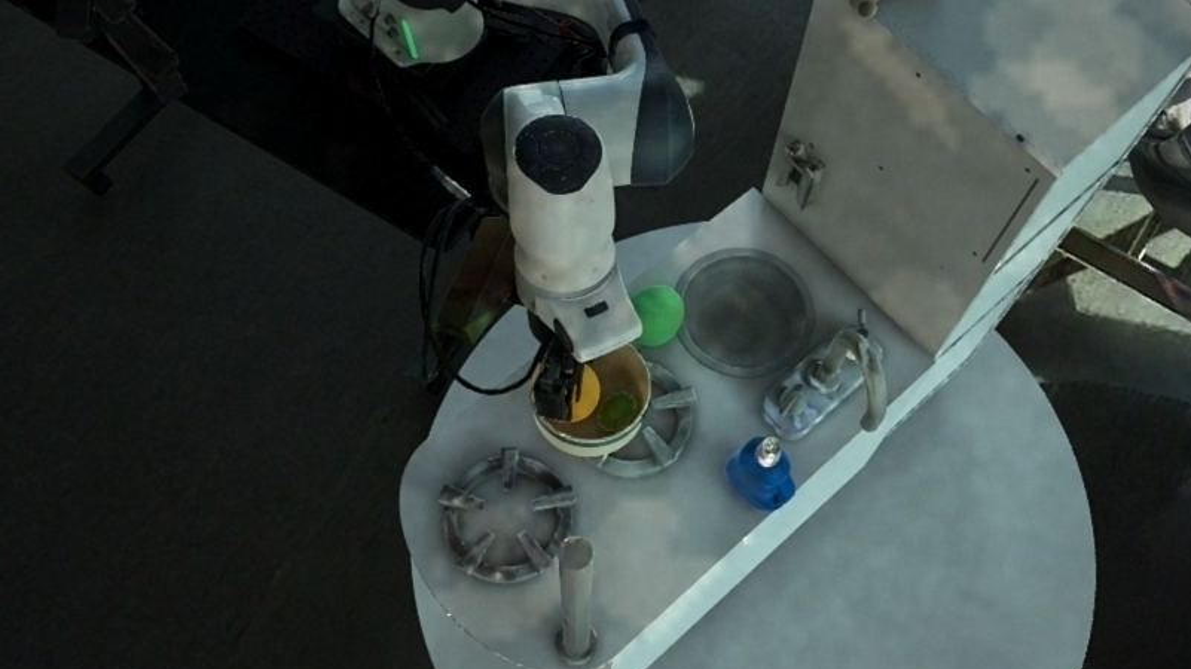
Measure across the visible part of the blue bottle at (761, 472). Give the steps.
True size ≈ 7.3 cm
Opposite edges: (739, 450), (789, 500)
Size in pixels = √((789 − 739)² + (500 − 450)²) = 71 px
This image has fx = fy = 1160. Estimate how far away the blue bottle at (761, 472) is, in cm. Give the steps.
Depth = focal length × true size / size in pixels = 1160 × 7.3 / 71 = 119.3 cm
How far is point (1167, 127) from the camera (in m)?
2.445
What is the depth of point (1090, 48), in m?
1.037
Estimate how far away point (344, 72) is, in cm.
183.2
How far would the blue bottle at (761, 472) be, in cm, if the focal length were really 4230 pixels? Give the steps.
Depth = focal length × true size / size in pixels = 4230 × 7.3 / 71 = 434.9 cm
